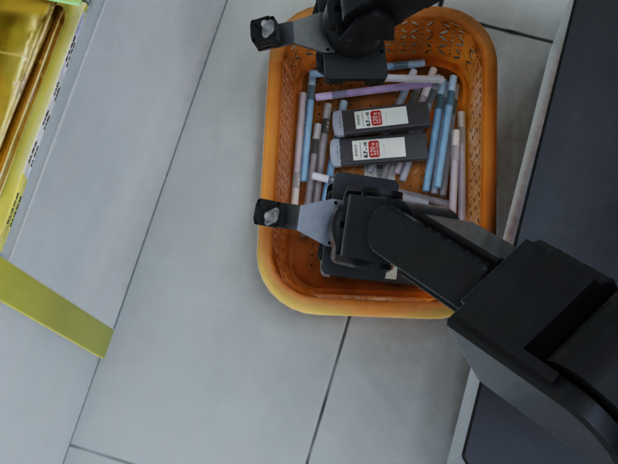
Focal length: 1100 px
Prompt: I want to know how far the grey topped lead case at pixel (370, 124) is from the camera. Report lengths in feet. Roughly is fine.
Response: 4 feet

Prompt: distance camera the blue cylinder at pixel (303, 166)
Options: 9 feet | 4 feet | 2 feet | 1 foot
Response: 4 feet

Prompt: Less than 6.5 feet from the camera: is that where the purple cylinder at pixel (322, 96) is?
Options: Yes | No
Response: Yes

